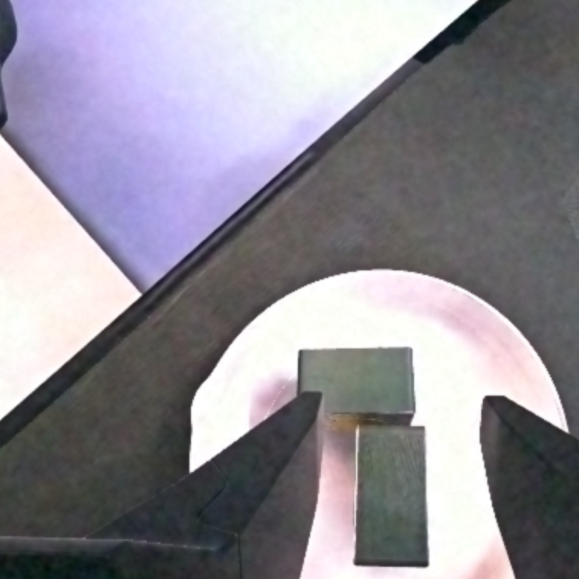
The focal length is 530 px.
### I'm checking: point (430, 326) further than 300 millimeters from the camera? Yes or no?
no

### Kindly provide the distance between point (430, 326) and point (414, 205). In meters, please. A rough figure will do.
approx 0.06 meters

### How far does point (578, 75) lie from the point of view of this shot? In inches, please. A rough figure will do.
Roughly 10 inches.

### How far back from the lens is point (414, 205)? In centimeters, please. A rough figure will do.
Around 23 centimeters.

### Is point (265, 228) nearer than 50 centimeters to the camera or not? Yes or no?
yes

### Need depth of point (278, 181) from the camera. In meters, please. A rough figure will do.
I'd say 0.24 meters.

